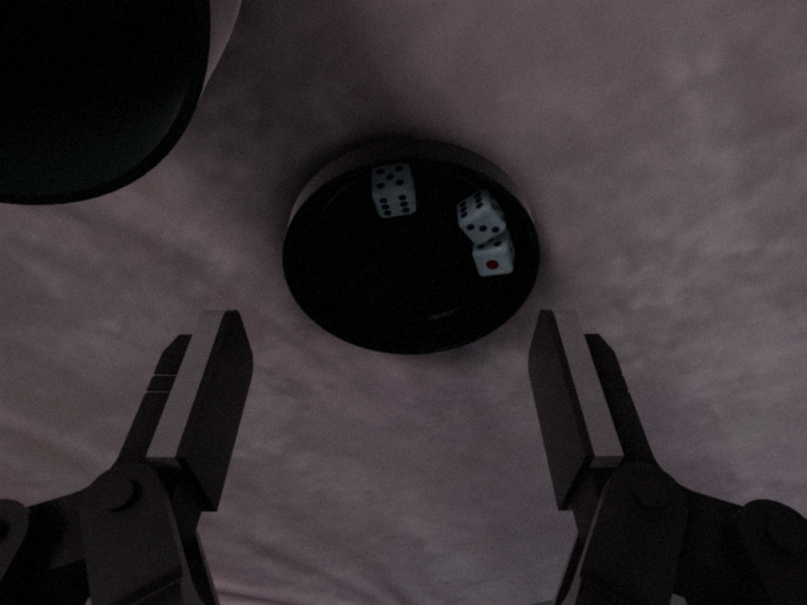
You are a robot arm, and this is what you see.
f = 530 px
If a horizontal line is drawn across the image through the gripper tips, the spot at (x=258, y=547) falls below it.
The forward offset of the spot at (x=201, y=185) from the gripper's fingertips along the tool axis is 2.4 inches.
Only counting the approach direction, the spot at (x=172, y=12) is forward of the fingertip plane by 2.0 inches.
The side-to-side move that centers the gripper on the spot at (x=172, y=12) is 2.0 inches left.
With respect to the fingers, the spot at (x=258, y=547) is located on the left.
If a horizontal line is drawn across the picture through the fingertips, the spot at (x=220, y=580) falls below it.
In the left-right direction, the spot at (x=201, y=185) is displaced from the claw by 2.4 inches left.
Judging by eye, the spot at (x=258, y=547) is 14.7 inches from the camera.
